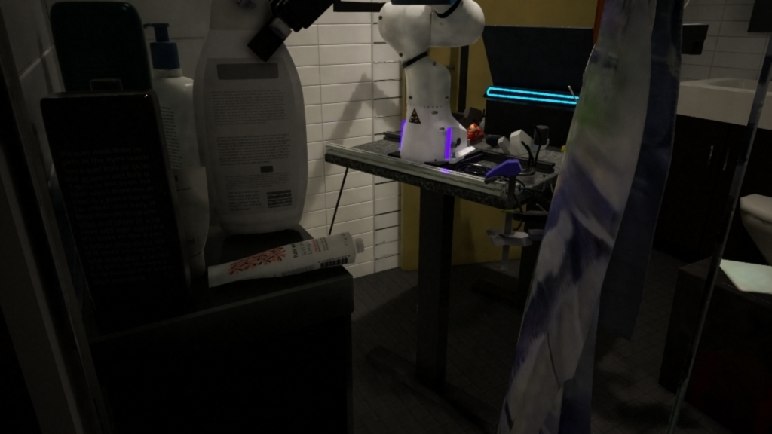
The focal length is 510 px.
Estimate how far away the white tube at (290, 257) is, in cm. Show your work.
Real size ≈ 13.7 cm
Endpoints: (208, 273), (364, 244)
Size in pixels = √((364 − 208)² + (273 − 244)²) = 159 px
Depth = focal length × real size / size in pixels = 510 × 13.7 / 159 = 43.9 cm
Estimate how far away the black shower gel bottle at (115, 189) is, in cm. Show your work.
Real size ≈ 16.6 cm
Endpoints: (96, 90), (140, 314)
Size in pixels = √((140 − 96)² + (314 − 90)²) = 228 px
Depth = focal length × real size / size in pixels = 510 × 16.6 / 228 = 37.1 cm
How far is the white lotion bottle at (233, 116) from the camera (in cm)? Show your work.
Real size ≈ 10.3 cm
Endpoints: (194, 120), (305, 110)
Size in pixels = √((305 − 194)² + (120 − 110)²) = 111 px
Depth = focal length × real size / size in pixels = 510 × 10.3 / 111 = 47.3 cm
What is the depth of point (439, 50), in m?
2.090
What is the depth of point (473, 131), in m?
1.568
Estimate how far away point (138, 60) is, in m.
0.506
